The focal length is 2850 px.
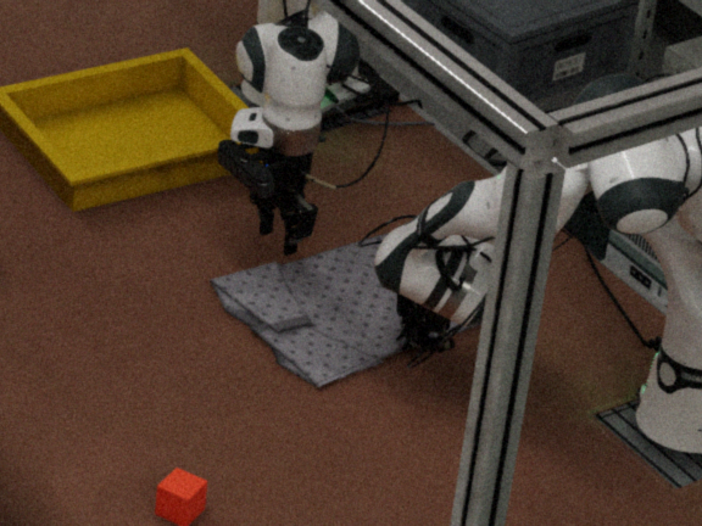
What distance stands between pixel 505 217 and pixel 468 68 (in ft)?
0.484

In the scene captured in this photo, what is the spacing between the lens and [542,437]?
4.162 metres

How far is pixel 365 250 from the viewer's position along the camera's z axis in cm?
451.3

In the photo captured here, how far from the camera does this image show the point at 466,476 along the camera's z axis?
9.268ft

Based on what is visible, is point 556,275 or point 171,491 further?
point 556,275

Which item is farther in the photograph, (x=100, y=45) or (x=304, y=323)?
(x=100, y=45)

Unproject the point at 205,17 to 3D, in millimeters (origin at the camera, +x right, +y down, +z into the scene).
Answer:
(-260, -439, 5089)

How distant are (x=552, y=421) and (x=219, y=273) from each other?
0.593 metres

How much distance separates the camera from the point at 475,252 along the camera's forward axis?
3985 millimetres

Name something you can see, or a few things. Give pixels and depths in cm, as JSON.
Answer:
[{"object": "tub", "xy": [118, 128], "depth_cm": 474.0}, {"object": "cables", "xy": [588, 253], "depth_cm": 455.7}, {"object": "orange-red block", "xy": [178, 487], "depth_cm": 389.7}]

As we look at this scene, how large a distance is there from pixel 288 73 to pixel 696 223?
676 mm

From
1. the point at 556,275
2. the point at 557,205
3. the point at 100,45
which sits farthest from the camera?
the point at 100,45

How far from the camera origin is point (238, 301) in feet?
14.279

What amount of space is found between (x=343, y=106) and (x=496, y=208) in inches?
42.87

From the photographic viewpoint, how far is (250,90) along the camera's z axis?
4816 mm

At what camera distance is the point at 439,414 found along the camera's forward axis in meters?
4.182

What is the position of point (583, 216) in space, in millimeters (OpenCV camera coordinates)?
(414, -84, 5081)

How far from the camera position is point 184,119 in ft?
15.696
